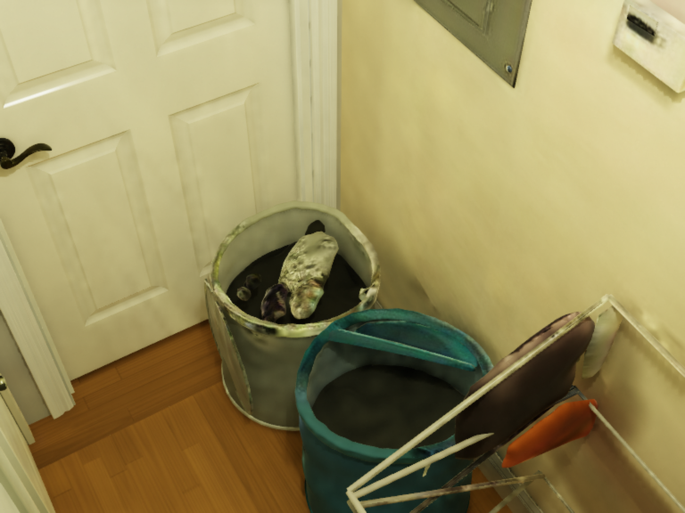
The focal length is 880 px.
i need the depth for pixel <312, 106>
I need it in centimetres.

About 225 centimetres

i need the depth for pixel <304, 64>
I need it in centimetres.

About 218 centimetres

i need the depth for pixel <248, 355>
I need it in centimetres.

About 233 centimetres

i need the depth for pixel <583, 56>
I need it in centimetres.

About 141 centimetres

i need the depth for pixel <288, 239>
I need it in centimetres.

About 255 centimetres

